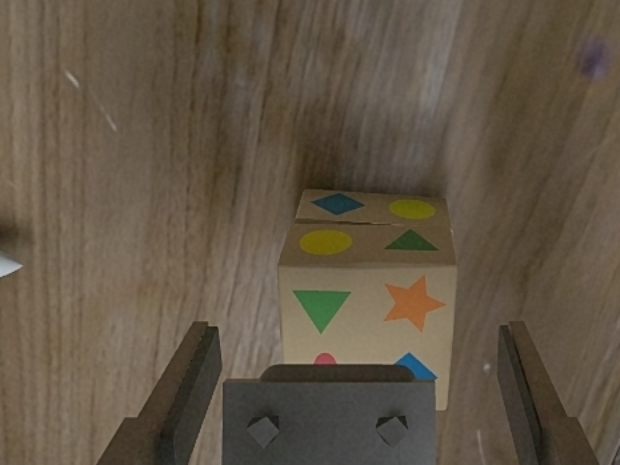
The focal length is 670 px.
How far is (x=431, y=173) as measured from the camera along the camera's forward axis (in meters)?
0.22

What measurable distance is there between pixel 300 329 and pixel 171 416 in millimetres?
48

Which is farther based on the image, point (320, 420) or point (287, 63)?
point (287, 63)

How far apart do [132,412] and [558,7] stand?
217 mm

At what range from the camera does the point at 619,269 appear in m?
0.23

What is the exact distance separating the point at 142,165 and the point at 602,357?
0.18 metres

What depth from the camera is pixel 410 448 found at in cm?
8.6

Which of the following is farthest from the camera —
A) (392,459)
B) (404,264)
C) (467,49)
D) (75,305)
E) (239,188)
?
(75,305)

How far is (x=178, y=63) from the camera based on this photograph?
21.4 cm

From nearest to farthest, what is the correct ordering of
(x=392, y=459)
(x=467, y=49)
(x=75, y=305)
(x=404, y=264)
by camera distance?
(x=392, y=459) < (x=404, y=264) < (x=467, y=49) < (x=75, y=305)

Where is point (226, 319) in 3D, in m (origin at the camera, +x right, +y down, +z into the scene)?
(-0.030, 0.032, 0.254)

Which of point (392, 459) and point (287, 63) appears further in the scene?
point (287, 63)

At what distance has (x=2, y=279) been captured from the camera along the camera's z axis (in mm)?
255

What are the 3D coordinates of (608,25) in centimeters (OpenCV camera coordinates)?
(9.3, -6.4, 19.5)

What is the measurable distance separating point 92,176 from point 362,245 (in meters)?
0.10

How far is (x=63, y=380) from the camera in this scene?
0.27m

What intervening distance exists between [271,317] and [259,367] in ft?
0.07

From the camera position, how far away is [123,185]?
23.5 cm

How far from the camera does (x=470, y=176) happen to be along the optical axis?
0.725ft

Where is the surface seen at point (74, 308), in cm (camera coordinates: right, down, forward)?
(-8.5, 2.7, 25.8)

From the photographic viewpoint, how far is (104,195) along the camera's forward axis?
237 millimetres

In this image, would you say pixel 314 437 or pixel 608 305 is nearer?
pixel 314 437

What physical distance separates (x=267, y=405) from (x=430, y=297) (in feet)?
0.34
